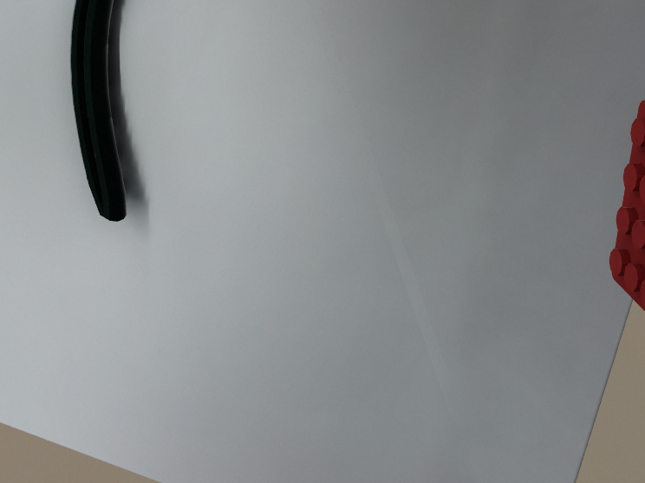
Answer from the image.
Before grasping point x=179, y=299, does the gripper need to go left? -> Yes
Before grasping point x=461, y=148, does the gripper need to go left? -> No
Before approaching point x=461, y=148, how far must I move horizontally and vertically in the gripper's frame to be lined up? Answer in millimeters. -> Right 59 millimeters, down 31 millimeters
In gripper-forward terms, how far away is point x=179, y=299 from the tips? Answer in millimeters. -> 142 millimeters
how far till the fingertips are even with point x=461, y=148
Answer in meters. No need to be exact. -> 0.11 meters
